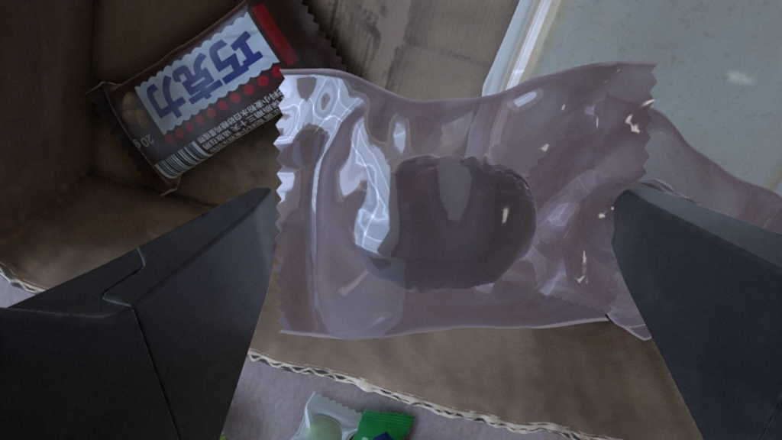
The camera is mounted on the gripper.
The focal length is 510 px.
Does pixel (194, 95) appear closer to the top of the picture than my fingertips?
yes
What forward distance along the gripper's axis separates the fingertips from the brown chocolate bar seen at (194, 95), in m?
0.059 meters
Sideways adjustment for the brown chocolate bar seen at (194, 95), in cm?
7.1 centimeters left
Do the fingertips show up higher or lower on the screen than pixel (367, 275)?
higher
